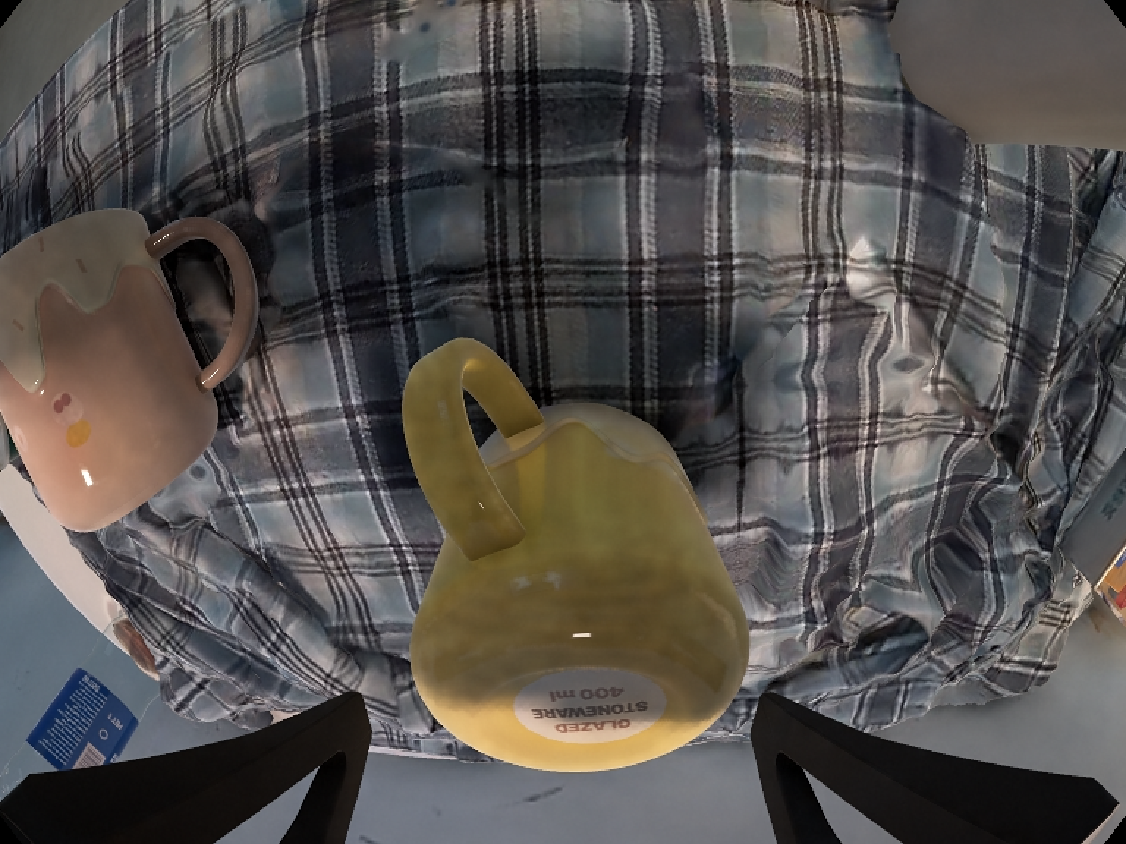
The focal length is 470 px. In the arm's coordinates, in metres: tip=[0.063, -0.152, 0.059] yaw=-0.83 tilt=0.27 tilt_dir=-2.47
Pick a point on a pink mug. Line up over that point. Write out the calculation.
Pink mug: pixel (100, 289)
Going straight down, the gripper lands at: (561, 710)
Offset right in the image ~ -0.142 m
Offset up in the image ~ 0.097 m
Image right, in the arm's axes = (cos(yaw), sin(yaw)) = (cos(-0.83), sin(-0.83)) = (0.675, -0.738)
Image up, in the arm's axes = (-sin(yaw), cos(yaw)) = (0.738, 0.675)
Move = offset right * image right + offset up * image up = -0.142 * (0.675, -0.738) + 0.097 * (0.738, 0.675) = (-0.024, 0.170) m
Target = tip + move = (0.063, -0.152) + (-0.024, 0.170) = (0.039, 0.018) m
Length of the move = sqrt((-0.024)**2 + 0.170**2) = 0.172 m
Lined up to begin with (within 0.02 m)? 0.172 >= 0.02, so no
